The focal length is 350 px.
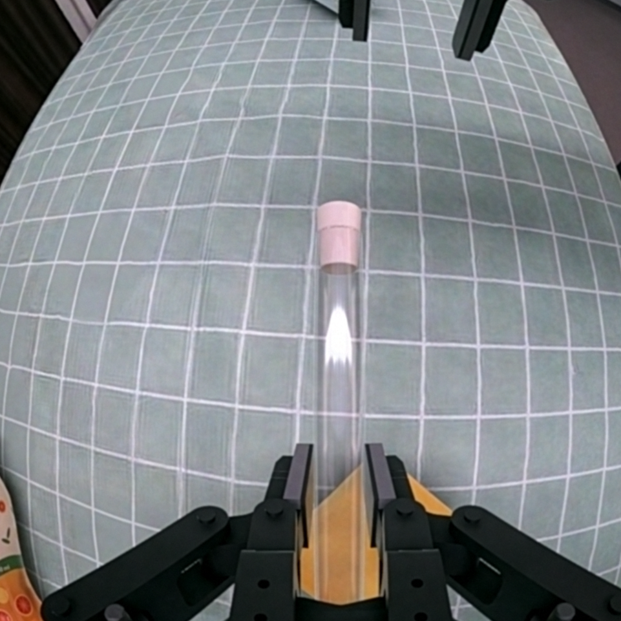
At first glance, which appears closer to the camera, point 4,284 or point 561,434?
point 561,434

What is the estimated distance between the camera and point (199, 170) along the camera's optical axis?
26.5 centimetres

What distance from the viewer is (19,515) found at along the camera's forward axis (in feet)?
0.653

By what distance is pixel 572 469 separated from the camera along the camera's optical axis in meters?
0.184

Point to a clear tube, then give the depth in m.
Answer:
(343, 462), 0.117 m

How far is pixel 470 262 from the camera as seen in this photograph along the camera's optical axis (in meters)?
0.230

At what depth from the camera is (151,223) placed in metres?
0.256

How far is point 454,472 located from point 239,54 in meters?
0.436

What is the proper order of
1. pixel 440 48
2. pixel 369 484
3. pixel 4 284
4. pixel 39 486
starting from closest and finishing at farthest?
1. pixel 369 484
2. pixel 39 486
3. pixel 4 284
4. pixel 440 48

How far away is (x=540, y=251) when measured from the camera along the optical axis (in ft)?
0.755

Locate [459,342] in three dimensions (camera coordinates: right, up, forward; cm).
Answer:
(9.8, -2.1, 21.7)

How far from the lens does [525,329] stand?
21.6 cm

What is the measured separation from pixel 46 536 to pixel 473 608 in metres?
0.339

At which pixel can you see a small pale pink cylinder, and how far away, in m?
(331, 212), 0.142 m

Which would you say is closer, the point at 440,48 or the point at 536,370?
the point at 536,370

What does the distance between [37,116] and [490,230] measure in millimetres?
555

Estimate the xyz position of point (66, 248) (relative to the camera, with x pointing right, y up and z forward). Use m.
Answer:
(-0.217, 0.055, 0.258)

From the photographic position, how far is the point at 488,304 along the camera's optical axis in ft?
0.730

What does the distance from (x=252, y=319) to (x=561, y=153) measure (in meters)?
0.321
